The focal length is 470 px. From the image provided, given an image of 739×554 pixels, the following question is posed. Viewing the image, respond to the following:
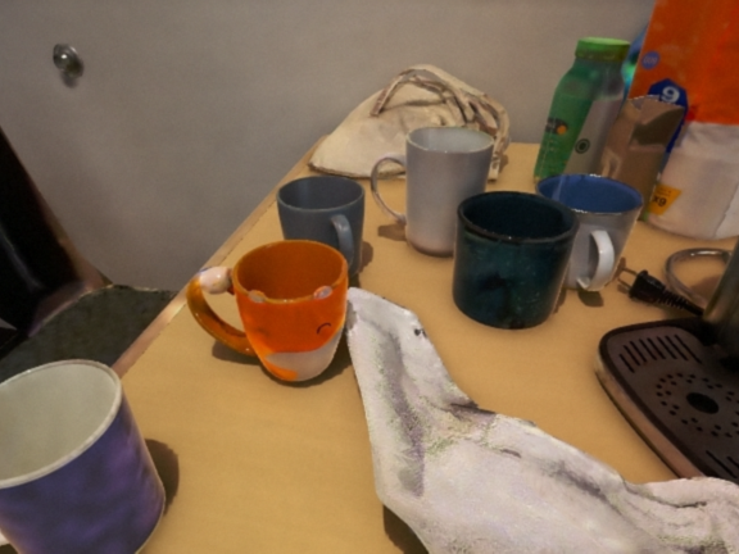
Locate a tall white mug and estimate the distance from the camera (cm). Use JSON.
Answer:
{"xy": [466, 159], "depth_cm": 45.8}

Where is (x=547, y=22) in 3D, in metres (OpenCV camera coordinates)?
(0.284, -0.408, 0.757)

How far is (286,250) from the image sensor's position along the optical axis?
37.9 cm

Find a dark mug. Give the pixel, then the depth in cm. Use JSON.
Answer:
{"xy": [497, 244], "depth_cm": 38.0}

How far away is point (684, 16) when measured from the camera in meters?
0.538

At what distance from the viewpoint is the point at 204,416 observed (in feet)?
1.132

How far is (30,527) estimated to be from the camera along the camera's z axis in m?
0.214

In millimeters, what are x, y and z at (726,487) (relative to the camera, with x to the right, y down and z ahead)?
(162, 96, 217)

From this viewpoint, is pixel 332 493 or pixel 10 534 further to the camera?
pixel 332 493

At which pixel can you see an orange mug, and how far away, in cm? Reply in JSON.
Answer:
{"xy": [290, 291], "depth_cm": 39.9}

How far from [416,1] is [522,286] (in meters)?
0.601

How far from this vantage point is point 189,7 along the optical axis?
84.5cm

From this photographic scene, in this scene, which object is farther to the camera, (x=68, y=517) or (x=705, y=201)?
(x=705, y=201)

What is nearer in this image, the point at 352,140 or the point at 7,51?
the point at 352,140

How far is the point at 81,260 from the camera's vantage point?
0.993 metres

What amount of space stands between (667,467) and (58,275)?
108.2cm

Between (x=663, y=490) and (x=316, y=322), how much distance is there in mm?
217

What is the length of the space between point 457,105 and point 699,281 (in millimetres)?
409

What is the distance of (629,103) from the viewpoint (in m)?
0.571

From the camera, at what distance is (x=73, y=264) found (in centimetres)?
98.5
